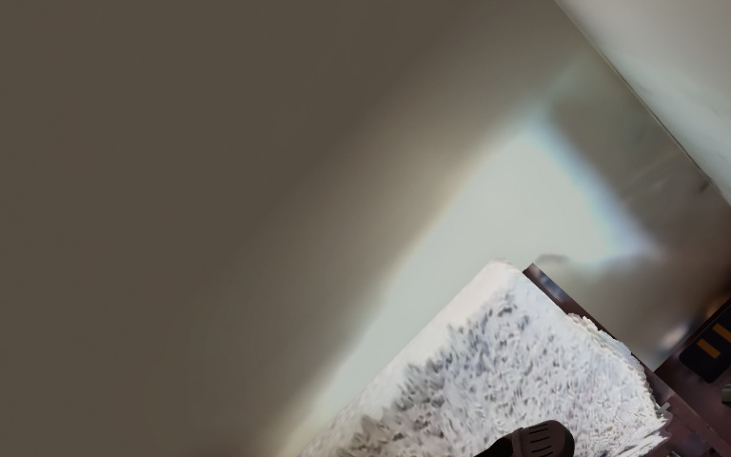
The surface at [427, 410]: less than 0.59 metres from camera?
A) Yes B) No
B
From where this photo was taken, how far away is the surface at [628, 360]?
A) 1.93 metres B) 1.16 metres
B
How far is the surface at [605, 349] from me, looking through this camera?
A) 1.20 metres B) 0.56 metres
A
Please verify whether the lens is less than 0.7 metres from the surface at [701, 370].
A) Yes B) No
B
How far is the surface at [444, 442] from me, looking through this camera?
A) 2.87 metres B) 0.62 metres C) 1.33 metres
C
Could you estimate how far the surface at [382, 387] is from the camera?
A) 1.50 metres B) 2.55 metres
A
